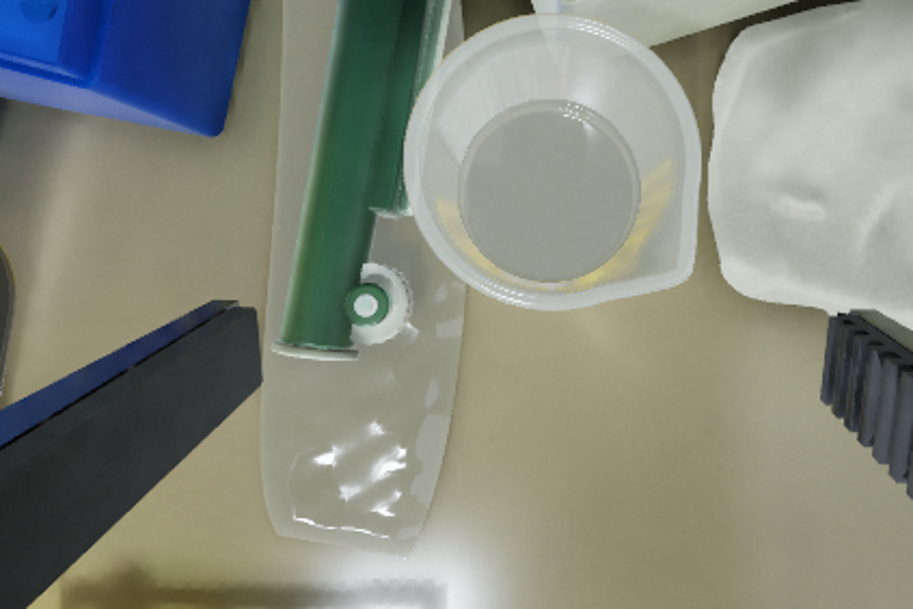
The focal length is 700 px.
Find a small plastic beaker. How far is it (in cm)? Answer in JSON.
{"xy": [538, 132], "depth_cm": 19.6}
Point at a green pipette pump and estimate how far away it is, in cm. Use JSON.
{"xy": [415, 9], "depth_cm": 19.1}
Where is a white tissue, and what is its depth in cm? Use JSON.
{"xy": [903, 141], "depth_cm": 20.0}
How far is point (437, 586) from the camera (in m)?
0.205
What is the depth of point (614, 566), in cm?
20.6
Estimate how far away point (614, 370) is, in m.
0.207
